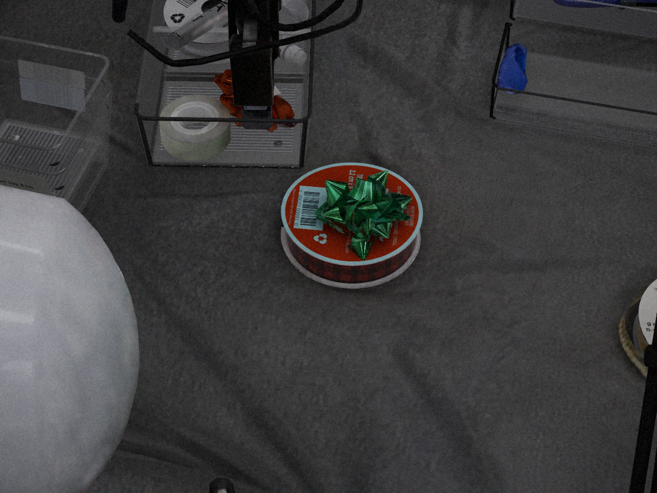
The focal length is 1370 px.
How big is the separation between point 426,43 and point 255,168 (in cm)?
20.0

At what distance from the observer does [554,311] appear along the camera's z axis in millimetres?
939

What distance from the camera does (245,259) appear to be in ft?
3.176

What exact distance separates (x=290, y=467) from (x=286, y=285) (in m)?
0.150

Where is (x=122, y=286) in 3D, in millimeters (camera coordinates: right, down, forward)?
(-59, 12, 396)

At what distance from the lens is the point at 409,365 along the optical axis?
0.907 metres

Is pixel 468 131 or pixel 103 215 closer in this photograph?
pixel 103 215

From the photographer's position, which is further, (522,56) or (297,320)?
(522,56)

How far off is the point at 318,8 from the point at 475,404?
0.422 meters

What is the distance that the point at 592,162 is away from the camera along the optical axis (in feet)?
3.404

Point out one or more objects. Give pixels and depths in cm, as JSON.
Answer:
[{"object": "marker", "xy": [206, 25], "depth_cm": 105.2}, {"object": "green gift bow", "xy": [374, 212], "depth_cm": 93.8}]

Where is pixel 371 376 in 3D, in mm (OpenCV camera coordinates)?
(28, 85, 900)

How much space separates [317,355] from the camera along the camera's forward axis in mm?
912

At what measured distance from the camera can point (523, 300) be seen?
0.946 m

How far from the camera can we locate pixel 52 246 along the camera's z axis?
0.369m

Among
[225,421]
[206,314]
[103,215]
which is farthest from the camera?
[103,215]

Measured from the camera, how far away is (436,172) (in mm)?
1029

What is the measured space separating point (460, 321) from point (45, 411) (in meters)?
0.598
